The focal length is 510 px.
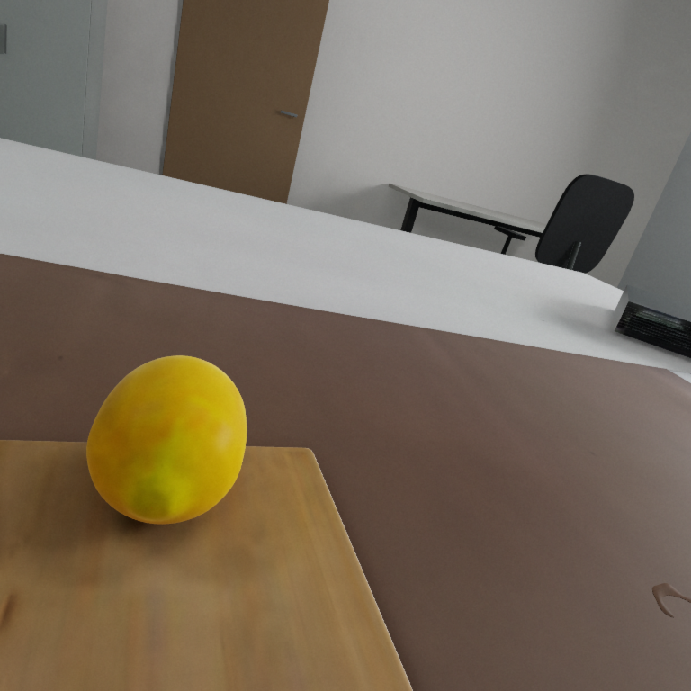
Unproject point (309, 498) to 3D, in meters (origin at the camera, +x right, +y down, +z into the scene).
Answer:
(-0.018, 0.077, 0.257)

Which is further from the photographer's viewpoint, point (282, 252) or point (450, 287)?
point (450, 287)

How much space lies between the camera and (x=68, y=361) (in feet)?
1.13

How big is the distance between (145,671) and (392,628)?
101 millimetres

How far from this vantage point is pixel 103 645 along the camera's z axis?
0.17 meters

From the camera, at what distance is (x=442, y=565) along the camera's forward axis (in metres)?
0.26

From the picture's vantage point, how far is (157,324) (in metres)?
0.43

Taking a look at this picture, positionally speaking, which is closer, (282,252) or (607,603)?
(607,603)

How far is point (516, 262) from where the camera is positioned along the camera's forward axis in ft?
4.64

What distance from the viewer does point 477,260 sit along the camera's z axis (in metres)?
1.26

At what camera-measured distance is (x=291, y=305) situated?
568mm

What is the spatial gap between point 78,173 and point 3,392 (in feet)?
2.70

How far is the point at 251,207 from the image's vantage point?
1.12 meters

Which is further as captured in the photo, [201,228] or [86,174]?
[86,174]

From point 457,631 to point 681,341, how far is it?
0.81m

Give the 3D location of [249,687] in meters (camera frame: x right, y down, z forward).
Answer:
(-0.031, 0.111, 0.165)

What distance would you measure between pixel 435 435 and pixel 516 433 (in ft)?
0.27
